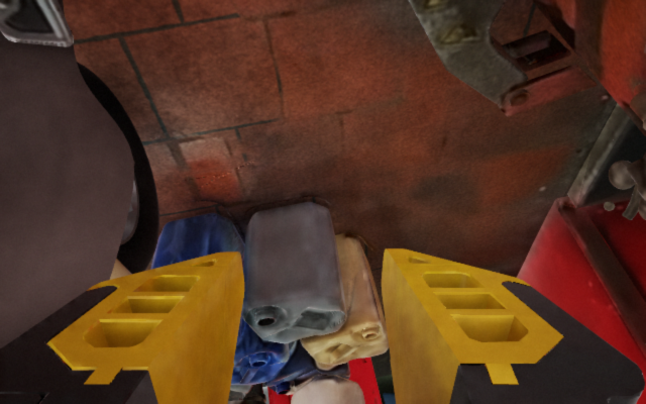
left/right shift for the spot at pixel (10, 301) (millimeters; use signs: + is right) = -276
the spot at pixel (111, 265) left/right from fingers (millimeters; use signs: + is right) = -204
gripper advance needed to reach the spot at pixel (111, 265) (millimeters) = 258
the spot at pixel (10, 301) ahead of fingertips along the gripper's axis (millimeters) = 210
the spot at pixel (22, 230) L/R of the jaws = left
